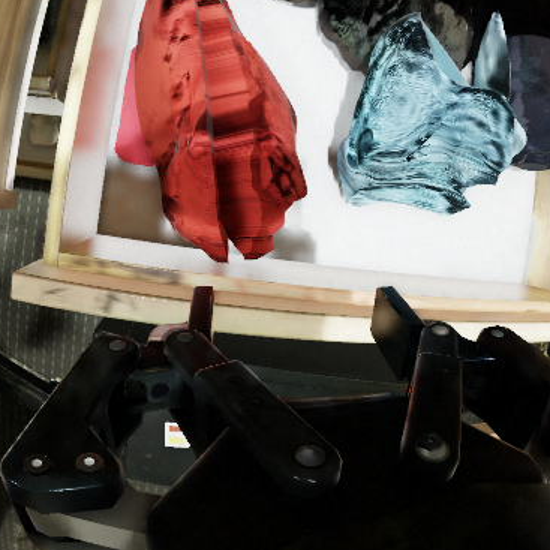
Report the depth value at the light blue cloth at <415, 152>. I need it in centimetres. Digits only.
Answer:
39.1
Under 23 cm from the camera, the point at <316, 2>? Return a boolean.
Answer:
False
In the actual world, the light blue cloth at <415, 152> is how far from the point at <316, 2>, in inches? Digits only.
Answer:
8.6
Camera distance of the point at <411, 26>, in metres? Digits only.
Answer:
0.324
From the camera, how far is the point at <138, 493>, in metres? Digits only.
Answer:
0.076
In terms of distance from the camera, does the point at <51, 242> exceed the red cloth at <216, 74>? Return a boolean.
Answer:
False
